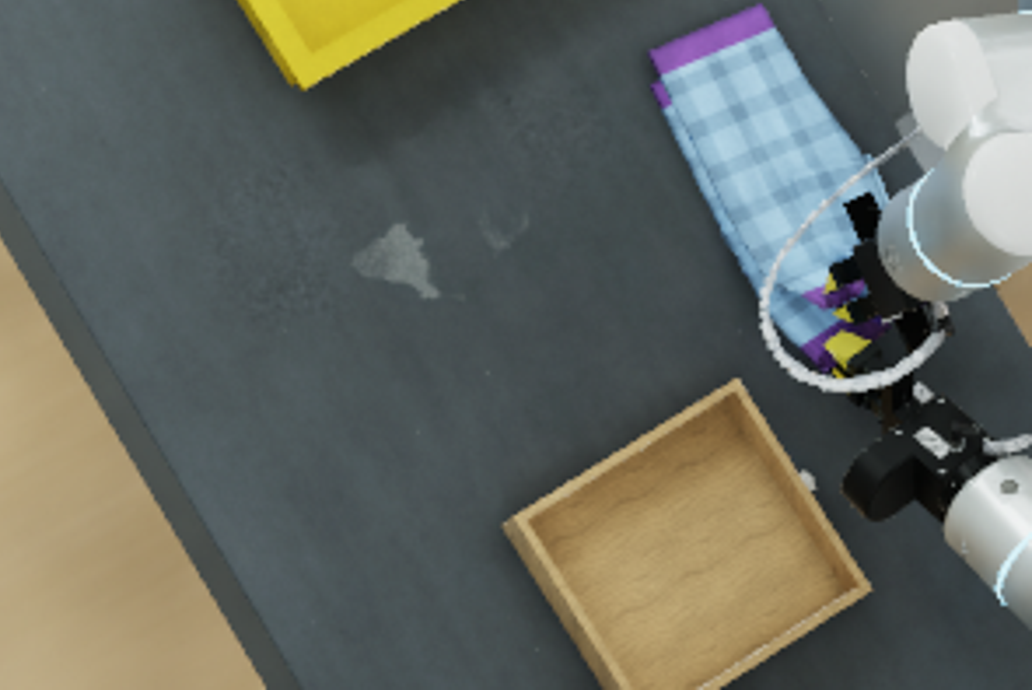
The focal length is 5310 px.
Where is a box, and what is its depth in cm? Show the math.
Pixel: (725, 520)
Edges: (566, 633), (812, 479)
Size in pixels = √((812 - 566)² + (633 - 479)²) = 290 px
Actual size ≈ 25.4 cm
Depth = focal length · actual size / size in pixels = 5310 · 25.4 / 290 = 465.1 cm
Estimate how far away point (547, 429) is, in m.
4.46
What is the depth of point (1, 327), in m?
5.18
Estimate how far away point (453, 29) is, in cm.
454.4
